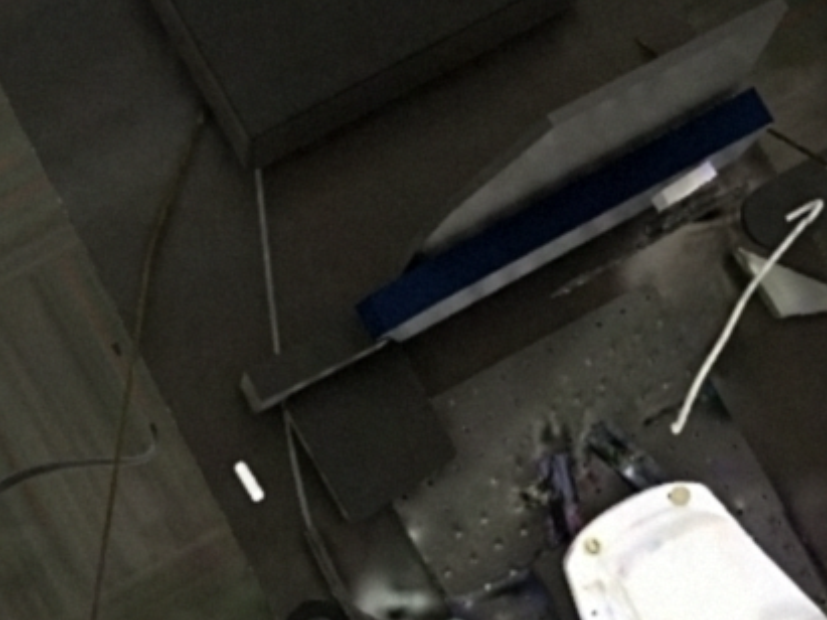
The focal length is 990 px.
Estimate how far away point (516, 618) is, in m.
0.856
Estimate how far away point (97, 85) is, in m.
0.900
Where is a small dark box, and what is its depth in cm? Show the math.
Location: (383, 449)
Edges: (314, 463), (430, 400)
Size in pixels = sqrt((430 - 314)**2 + (463 - 400)**2) = 132 px
Actual size ~ 11.1 cm
Depth = focal length * actual size / size in pixels = 990 * 11.1 / 132 = 83.2 cm
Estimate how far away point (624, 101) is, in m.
0.579
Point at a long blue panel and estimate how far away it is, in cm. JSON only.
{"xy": [498, 234], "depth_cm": 71.5}
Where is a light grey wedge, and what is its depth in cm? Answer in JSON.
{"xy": [797, 290], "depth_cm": 89.3}
